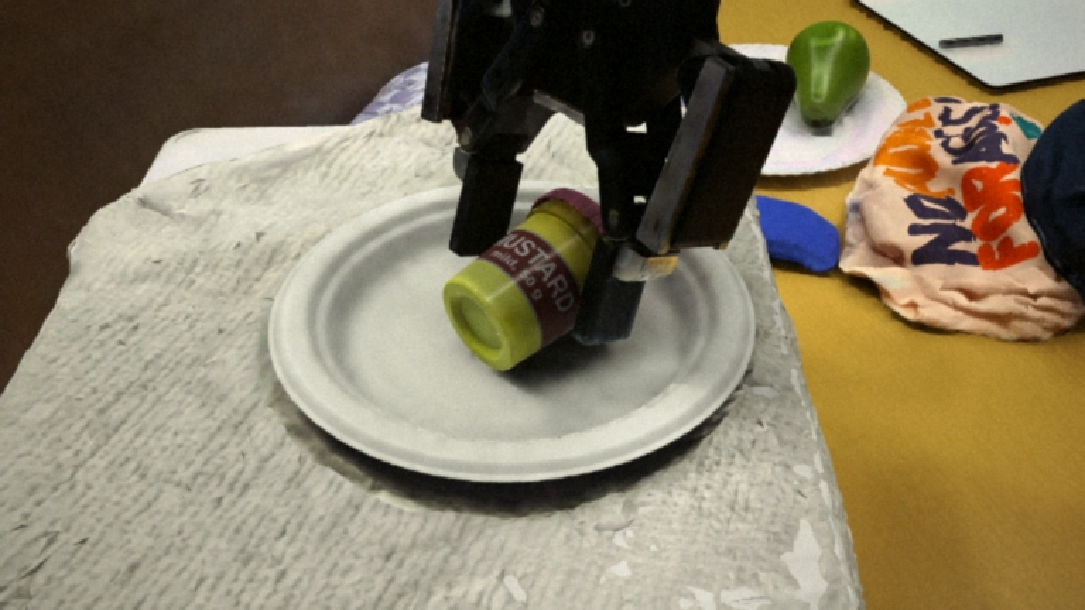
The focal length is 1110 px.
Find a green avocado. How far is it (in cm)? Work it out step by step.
Position in the image: (821, 100)
Endpoints: (819, 22), (841, 114)
Apparent span = √((841 − 819)² + (114 − 22)²) = 95 px
Real span ≈ 7.6 cm
Distance from the camera = focal length × real span / apparent span = 1110 × 7.6 / 95 = 88.8 cm
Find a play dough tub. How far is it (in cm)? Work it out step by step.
Position in the image: (523, 317)
Endpoints: (463, 343), (598, 231)
Apparent span = √((598 − 463)² + (343 − 231)²) = 175 px
Real span ≈ 6.3 cm
Distance from the camera = focal length × real span / apparent span = 1110 × 6.3 / 175 = 40.0 cm
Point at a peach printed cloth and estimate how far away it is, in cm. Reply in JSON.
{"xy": [916, 218], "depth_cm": 68.6}
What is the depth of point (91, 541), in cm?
33.1
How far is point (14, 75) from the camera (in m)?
0.535
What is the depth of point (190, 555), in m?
0.329
